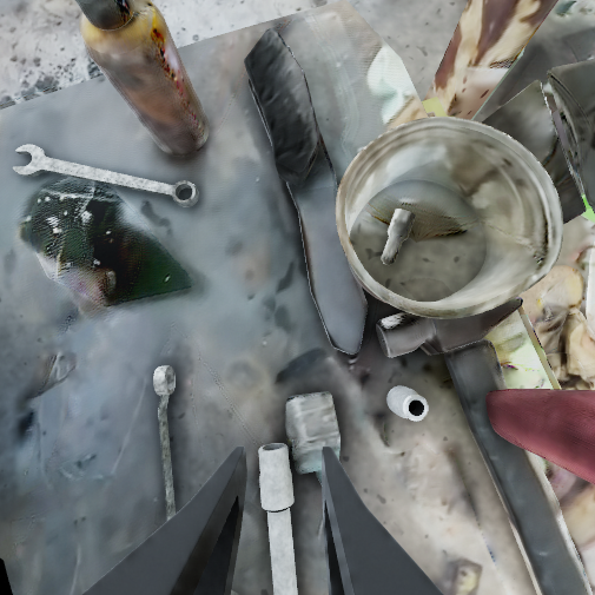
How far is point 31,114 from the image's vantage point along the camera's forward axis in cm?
29.5

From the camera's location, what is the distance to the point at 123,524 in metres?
0.241

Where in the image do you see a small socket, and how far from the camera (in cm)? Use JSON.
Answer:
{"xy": [402, 395], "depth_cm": 22.7}

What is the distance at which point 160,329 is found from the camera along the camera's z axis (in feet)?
0.862

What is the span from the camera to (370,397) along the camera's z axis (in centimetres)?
25.0

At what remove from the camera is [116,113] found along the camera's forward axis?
0.293 m

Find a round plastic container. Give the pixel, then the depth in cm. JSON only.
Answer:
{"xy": [478, 170], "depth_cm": 19.7}

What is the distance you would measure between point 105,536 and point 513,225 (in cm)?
34.2

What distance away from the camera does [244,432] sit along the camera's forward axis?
0.249 m

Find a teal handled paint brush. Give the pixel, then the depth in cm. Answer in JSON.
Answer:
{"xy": [305, 440], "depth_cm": 23.5}

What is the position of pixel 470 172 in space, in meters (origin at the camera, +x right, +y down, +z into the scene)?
(0.106, -0.076, 0.202)

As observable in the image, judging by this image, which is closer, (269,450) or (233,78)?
(269,450)

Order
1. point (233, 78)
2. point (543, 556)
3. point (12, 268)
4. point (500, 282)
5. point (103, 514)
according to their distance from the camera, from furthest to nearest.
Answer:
point (233, 78) → point (12, 268) → point (103, 514) → point (543, 556) → point (500, 282)

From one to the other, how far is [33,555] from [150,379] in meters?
0.143

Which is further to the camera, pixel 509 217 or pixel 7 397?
pixel 7 397

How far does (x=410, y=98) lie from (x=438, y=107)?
4.2cm

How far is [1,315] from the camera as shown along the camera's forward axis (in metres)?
0.268

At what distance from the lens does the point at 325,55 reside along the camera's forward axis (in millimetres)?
297

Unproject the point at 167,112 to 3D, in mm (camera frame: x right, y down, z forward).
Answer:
(-87, -125, 232)

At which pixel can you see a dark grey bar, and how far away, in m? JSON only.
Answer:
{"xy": [562, 581], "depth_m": 0.210}

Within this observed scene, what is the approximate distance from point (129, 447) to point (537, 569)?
294 millimetres
